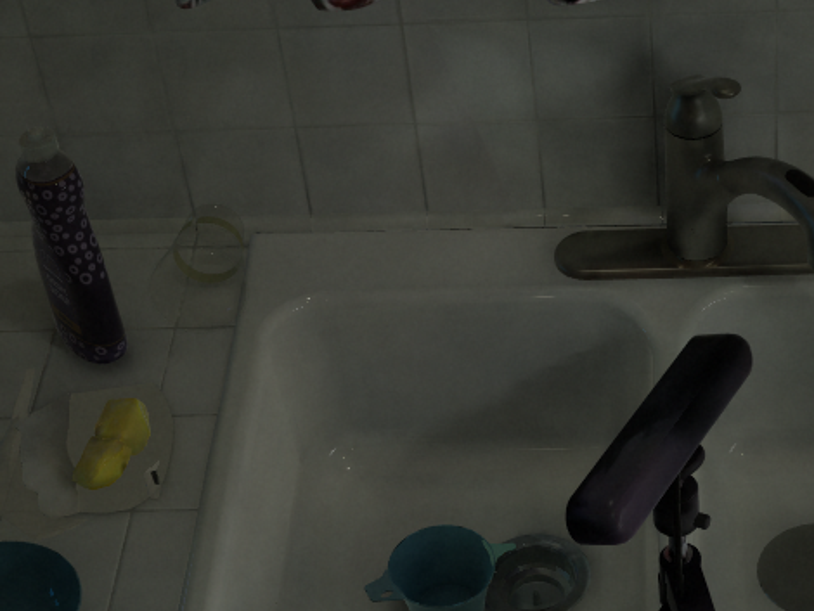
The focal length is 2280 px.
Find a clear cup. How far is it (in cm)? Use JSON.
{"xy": [205, 267], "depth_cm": 212.7}
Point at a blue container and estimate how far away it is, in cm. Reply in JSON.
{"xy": [445, 580], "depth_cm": 208.8}
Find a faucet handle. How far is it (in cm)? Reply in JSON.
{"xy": [691, 99], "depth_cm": 195.6}
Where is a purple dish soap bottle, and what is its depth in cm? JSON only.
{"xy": [78, 319], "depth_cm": 200.9}
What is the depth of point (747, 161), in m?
1.91
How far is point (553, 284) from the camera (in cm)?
208.1
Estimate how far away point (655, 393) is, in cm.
128.0
